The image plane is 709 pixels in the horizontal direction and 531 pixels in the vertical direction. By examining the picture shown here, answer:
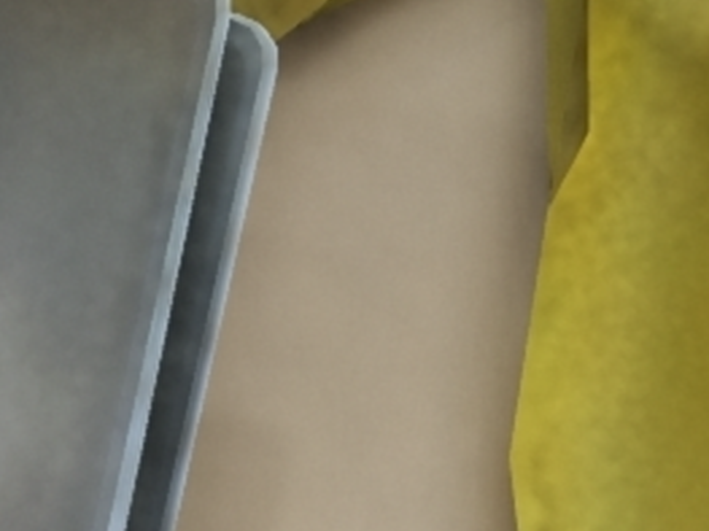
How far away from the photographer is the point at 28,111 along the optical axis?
3.98 inches

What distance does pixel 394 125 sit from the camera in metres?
0.154

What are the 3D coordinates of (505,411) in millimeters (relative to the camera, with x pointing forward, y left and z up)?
(149, -15, -14)

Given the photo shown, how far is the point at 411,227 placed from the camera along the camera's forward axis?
15.3cm

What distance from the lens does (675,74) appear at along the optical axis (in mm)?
141

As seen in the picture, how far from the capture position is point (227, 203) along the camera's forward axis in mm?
104

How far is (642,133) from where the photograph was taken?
0.470 feet

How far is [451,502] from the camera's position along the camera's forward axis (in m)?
0.149

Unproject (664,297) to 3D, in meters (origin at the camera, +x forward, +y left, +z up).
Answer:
(0.143, -0.028, -0.003)

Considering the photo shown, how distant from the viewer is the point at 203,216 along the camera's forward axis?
0.105 metres

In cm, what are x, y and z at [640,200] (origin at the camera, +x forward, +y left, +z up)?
(14.4, -2.6, 0.6)

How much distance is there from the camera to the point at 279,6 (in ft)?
0.489
